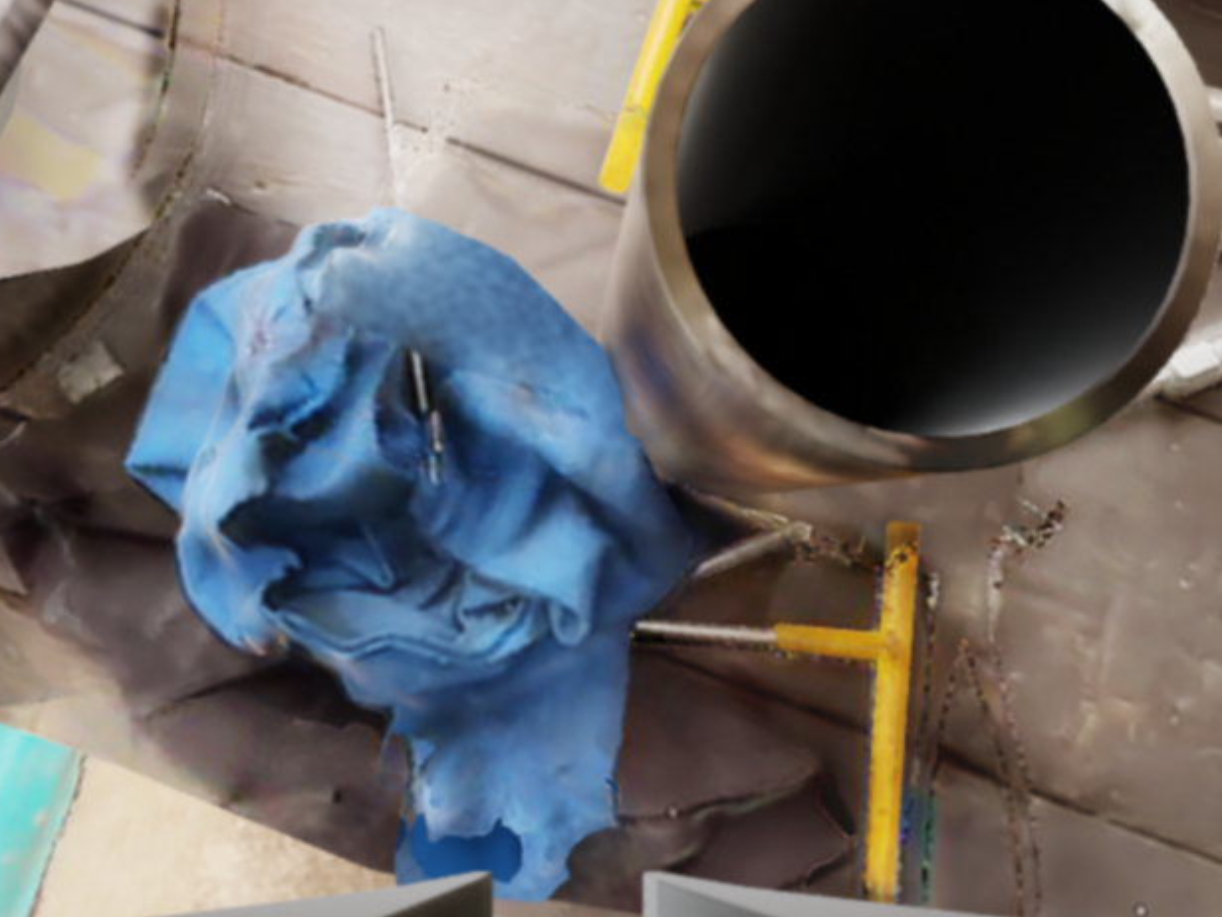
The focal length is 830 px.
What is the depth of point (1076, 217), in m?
0.16
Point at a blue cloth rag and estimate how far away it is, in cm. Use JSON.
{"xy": [286, 384], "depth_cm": 20.0}
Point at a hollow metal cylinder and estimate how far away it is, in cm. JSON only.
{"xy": [824, 243], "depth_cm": 26.7}
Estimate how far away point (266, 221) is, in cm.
27.6
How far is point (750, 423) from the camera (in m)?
0.14
